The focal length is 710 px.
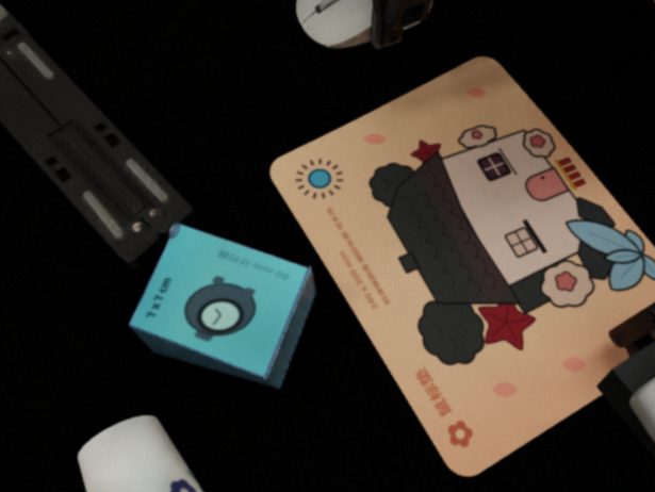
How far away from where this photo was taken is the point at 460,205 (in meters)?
0.514

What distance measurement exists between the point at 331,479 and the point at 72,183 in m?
0.275

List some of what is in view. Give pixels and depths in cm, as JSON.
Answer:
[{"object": "black folded laptop stand", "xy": [51, 113], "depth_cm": 53.5}, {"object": "cartoon mousepad", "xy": [494, 272], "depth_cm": 49.4}, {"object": "small blue box", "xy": [217, 285], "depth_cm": 42.6}]

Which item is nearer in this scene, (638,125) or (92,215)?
(92,215)

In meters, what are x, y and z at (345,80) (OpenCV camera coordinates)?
(0.014, -0.132, 0.561)

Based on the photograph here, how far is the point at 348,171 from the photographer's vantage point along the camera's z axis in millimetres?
526

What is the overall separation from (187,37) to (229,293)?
0.848ft

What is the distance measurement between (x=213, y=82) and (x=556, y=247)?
0.291 metres

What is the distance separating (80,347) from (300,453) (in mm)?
164

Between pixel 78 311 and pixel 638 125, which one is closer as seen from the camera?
pixel 78 311

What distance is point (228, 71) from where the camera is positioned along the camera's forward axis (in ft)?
1.853

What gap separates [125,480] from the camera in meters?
0.387

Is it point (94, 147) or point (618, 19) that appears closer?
point (94, 147)

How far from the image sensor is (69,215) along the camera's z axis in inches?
20.30

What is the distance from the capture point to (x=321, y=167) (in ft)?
1.730

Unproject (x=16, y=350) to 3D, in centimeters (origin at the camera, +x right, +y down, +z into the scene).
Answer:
(-20.9, 7.0, 47.6)

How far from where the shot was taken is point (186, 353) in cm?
44.3

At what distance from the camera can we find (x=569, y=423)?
17.93 inches
